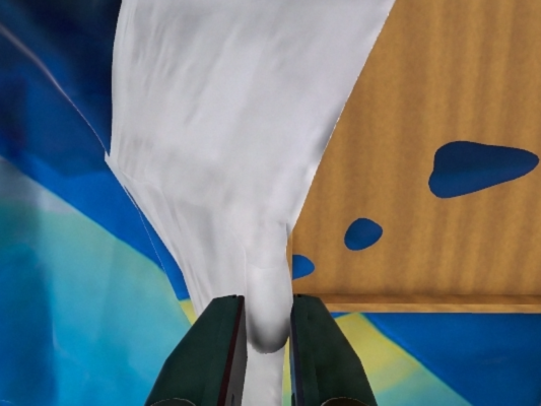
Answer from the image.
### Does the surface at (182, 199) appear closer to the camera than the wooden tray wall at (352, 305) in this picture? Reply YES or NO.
YES

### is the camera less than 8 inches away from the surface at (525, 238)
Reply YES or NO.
NO

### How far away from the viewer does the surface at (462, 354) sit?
13.2 inches

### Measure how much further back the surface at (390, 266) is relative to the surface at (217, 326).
9.3 inches

